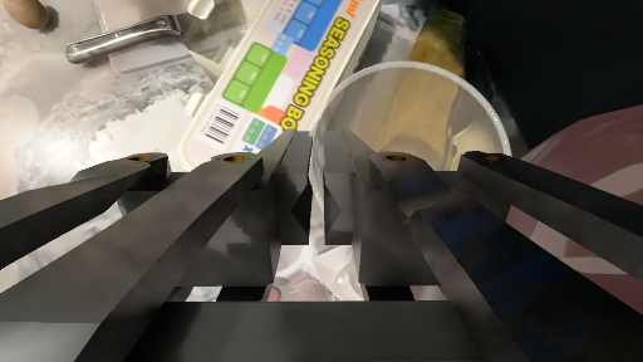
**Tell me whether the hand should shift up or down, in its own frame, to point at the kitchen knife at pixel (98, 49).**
up

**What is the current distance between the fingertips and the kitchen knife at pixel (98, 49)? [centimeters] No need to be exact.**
around 31 centimetres

